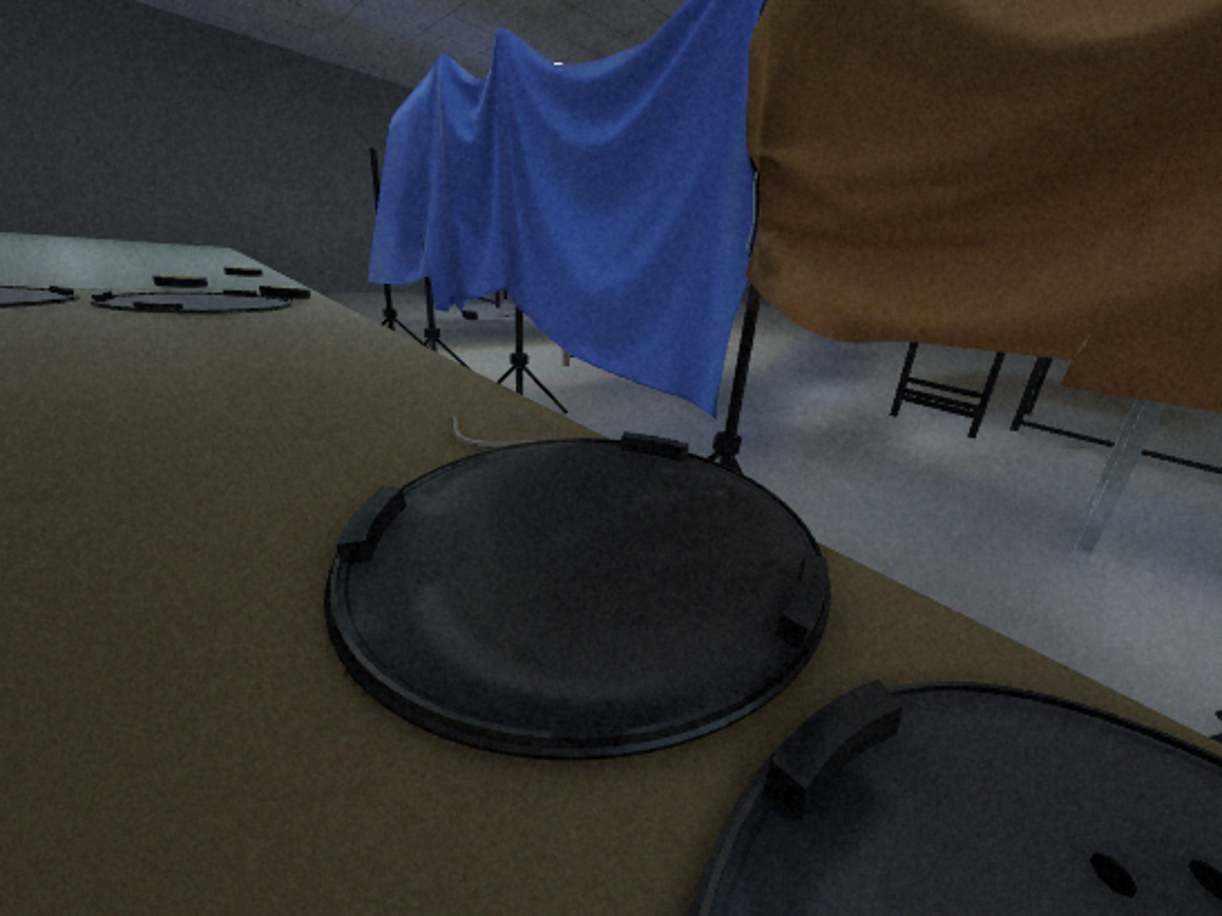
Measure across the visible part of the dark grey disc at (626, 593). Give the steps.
Actual span ≈ 17.2 cm
Opposite edges: (326, 623), (828, 574)
Span in the image = √((828 − 326)² + (623 − 574)²) = 504 px
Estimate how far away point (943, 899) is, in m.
0.093
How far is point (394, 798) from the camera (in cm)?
10.3
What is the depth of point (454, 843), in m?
0.096
